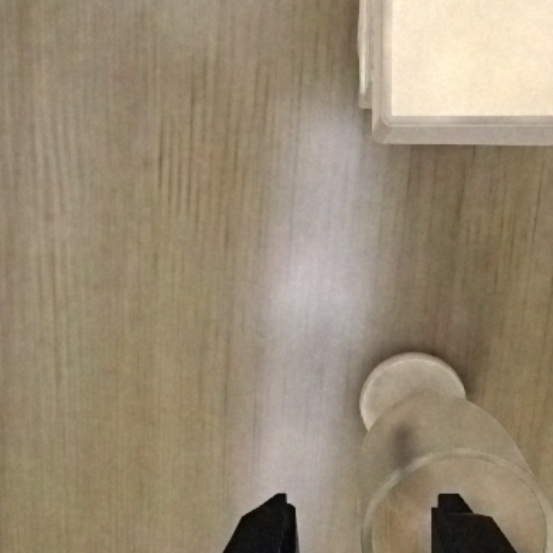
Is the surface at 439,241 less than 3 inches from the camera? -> No
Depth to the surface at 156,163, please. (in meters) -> Depth: 0.136 meters.
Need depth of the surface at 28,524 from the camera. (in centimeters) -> About 18.3 centimeters from the camera.
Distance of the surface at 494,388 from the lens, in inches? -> 5.1 inches or so.
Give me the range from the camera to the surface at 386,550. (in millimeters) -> The surface at 386,550 sits about 97 millimeters away.
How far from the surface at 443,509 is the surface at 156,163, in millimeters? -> About 139 millimeters.
